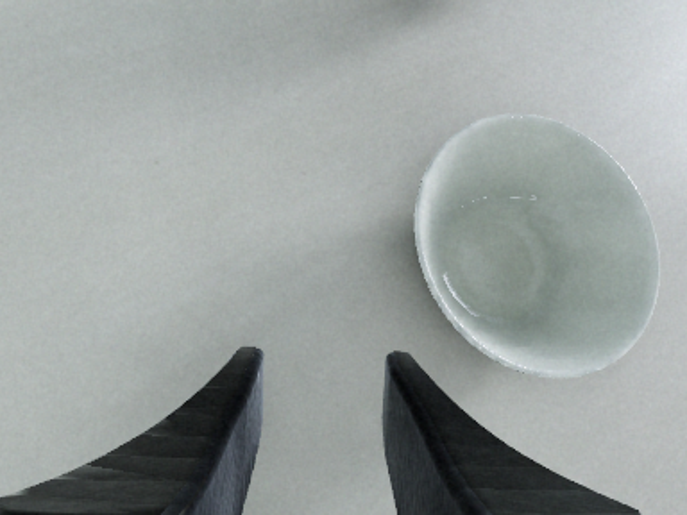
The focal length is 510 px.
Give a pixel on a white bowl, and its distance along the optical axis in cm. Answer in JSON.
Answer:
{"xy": [578, 233], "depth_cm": 28.5}

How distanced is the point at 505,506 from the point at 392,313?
0.207 meters

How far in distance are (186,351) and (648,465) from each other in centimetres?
25.9

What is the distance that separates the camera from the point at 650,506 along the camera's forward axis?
0.902 feet

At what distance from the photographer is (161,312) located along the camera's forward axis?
0.803 ft

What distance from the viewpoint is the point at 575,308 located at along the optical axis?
273 millimetres

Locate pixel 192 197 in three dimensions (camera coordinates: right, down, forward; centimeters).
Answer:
(-7.7, -3.1, 26.2)

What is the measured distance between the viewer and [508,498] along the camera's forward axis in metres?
0.066

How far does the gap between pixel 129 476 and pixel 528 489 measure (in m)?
0.054

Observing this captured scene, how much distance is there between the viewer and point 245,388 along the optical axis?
10.2cm

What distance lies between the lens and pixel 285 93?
28.9 cm

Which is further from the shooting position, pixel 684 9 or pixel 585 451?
pixel 684 9

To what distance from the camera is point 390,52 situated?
0.313 m

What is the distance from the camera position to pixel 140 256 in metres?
0.249

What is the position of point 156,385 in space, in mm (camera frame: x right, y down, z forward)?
(-86, 59, 236)

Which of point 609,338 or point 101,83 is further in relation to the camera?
point 101,83

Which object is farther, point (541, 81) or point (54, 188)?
point (541, 81)

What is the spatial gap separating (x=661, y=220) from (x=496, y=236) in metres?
0.127
